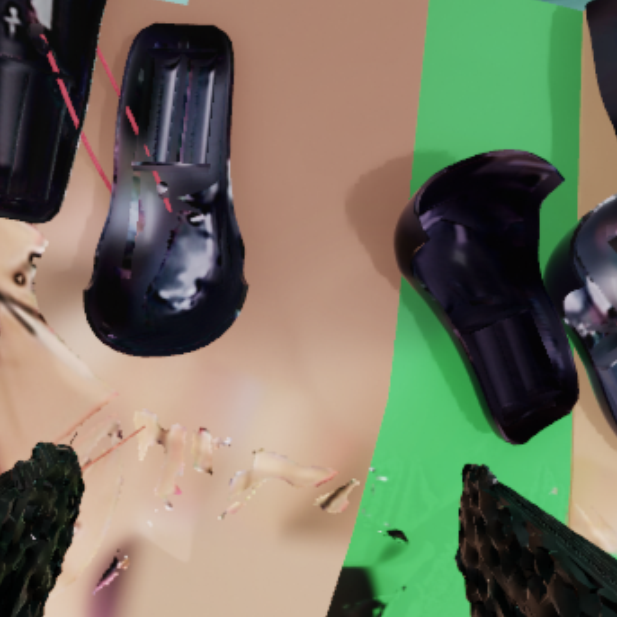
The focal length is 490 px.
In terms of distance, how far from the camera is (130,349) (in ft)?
0.573

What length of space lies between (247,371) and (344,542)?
98mm

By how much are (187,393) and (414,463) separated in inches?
4.78

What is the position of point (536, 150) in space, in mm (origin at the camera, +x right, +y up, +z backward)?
(118, 87, -273)

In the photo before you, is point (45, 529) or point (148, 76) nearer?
point (45, 529)

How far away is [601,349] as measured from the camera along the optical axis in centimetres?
28.4

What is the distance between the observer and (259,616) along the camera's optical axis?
243 millimetres

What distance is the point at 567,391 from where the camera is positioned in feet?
0.880

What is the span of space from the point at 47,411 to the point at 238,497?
0.098m

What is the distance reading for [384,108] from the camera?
0.245 metres

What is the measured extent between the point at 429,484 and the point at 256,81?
22.0 centimetres

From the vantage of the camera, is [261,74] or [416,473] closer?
[261,74]

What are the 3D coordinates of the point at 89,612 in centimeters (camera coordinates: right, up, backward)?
(-10.3, -13.7, -22.0)

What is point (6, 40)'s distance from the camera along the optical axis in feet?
0.603

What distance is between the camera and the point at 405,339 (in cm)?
25.8

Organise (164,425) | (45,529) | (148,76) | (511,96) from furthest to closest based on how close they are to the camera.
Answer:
(511,96), (164,425), (148,76), (45,529)

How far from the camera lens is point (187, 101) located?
20.8 centimetres
